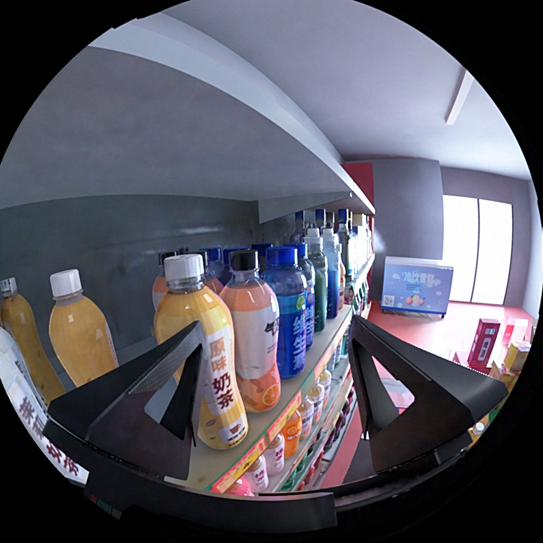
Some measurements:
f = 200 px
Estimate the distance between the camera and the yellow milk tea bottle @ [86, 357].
4 inches.
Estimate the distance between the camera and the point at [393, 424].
2 inches.
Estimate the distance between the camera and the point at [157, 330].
5 inches.
